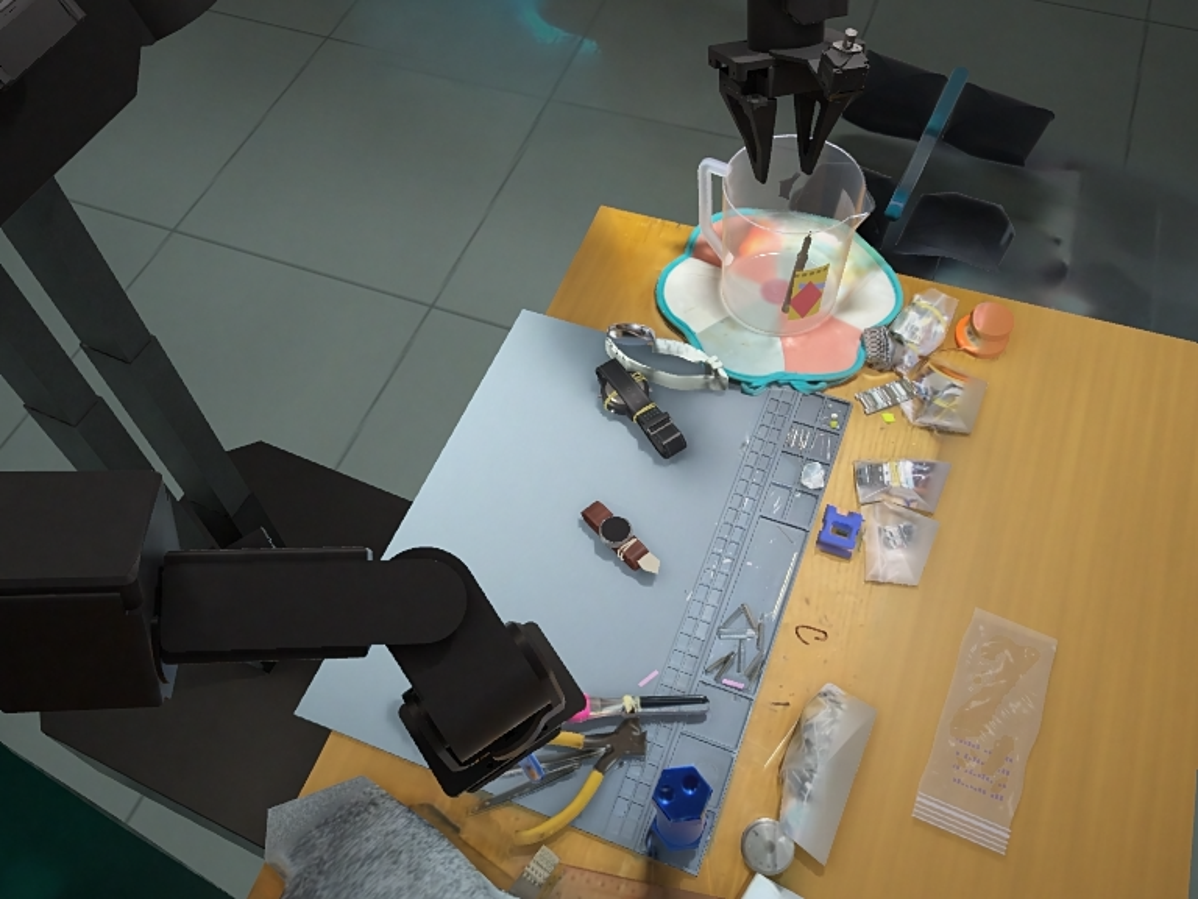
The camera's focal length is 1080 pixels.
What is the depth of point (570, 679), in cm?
67.3
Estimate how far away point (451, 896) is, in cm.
74.6
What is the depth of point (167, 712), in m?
1.718
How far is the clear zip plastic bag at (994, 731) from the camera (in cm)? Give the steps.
Actual span ≈ 6.8 cm
Opposite edges: (940, 716), (1033, 743)
Span in the image = √((1033 − 940)² + (743 − 716)²) = 97 px
Depth = focal length × actual span ÷ span in the image = 1080 × 6.8 ÷ 97 = 75.7 cm
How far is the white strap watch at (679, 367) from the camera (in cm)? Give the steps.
Actual span ≈ 12.1 cm
Opposite edges: (606, 335), (726, 388)
Span in the image = √((726 − 606)² + (388 − 335)²) = 131 px
Depth = focal length × actual span ÷ span in the image = 1080 × 12.1 ÷ 131 = 99.8 cm
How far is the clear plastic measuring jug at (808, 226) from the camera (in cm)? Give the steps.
Actual span ≈ 14.8 cm
Opposite edges: (717, 254), (874, 207)
Span in the image = √((874 − 717)² + (254 − 207)²) = 164 px
Depth = focal length × actual span ÷ span in the image = 1080 × 14.8 ÷ 164 = 97.5 cm
